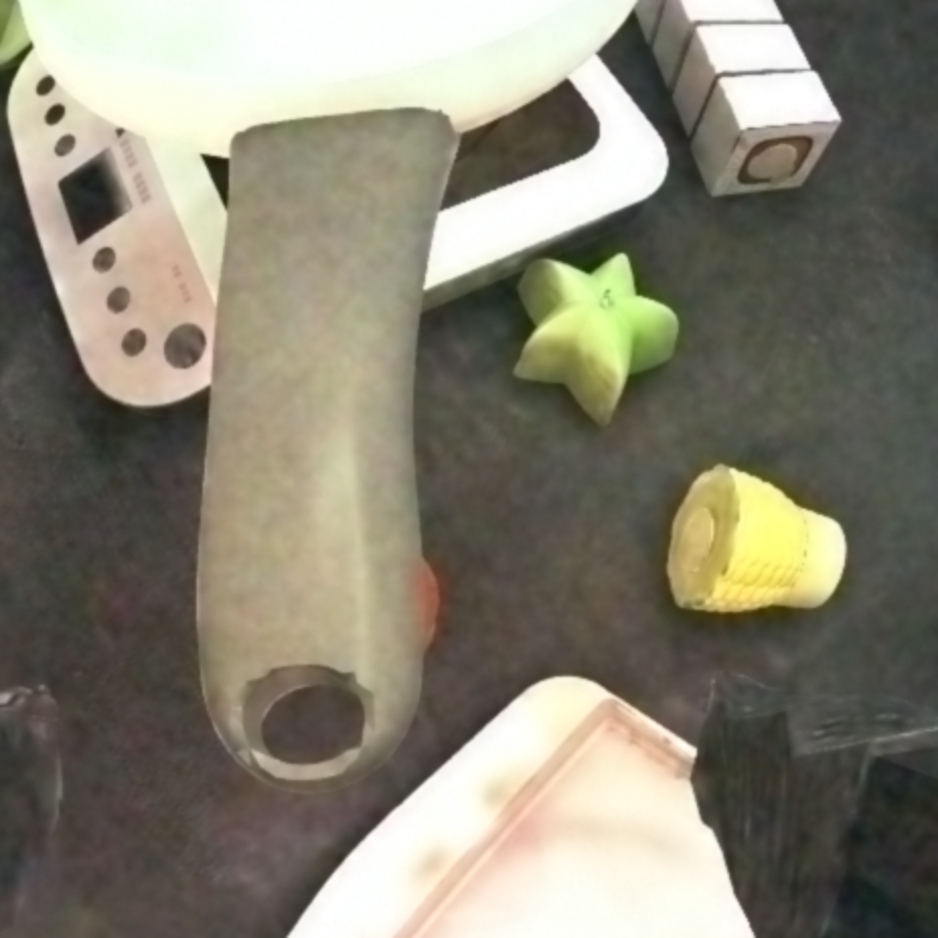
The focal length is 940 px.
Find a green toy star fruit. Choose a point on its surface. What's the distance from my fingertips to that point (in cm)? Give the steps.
Where the fingertips would meet: at (377, 723), depth ≈ 8.0 cm
Green toy star fruit: at (574, 304), depth ≈ 25.1 cm
Forward = object depth - fingertip depth = 25.1 - 8.0 = 17.1 cm
Right of the fingertips ≈ 5.0 cm
Down from the fingertips ≈ -4.5 cm
Straight-line distance = √(forward² + right² + down²) = √(17.1² + 5.0² + (-4.5)²) = 18.4 cm
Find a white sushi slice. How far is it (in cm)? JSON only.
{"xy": [797, 126], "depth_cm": 27.1}
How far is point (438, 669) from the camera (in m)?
0.236
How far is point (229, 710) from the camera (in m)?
0.075
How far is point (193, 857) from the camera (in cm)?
21.3
